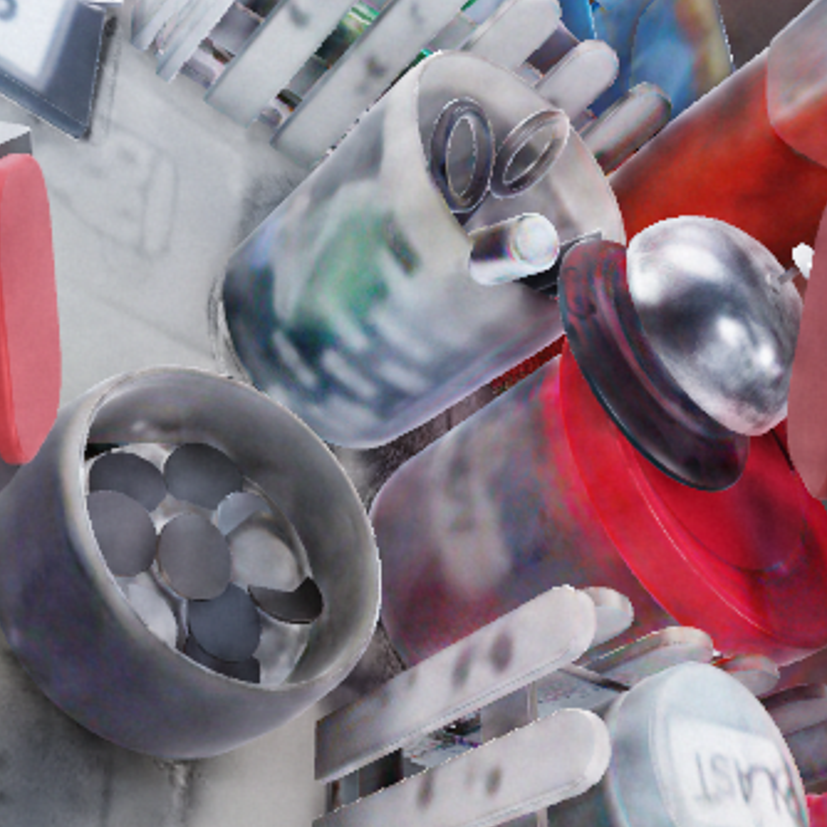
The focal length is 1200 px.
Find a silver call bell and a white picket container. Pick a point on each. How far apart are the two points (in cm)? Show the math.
Silver call bell: pixel (692, 355), depth ≈ 30.7 cm
White picket container: pixel (498, 758), depth ≈ 28.3 cm
Gap across the image ≈ 11.1 cm
Depth gap = 30.7 - 28.3 = 2.4 cm
Straight-line distance = √(gap across the image² + depth gap²) = √(11.1² + 2.4²) = 11.4 cm
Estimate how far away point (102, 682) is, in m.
0.279
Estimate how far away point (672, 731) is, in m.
0.270
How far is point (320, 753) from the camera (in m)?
0.343
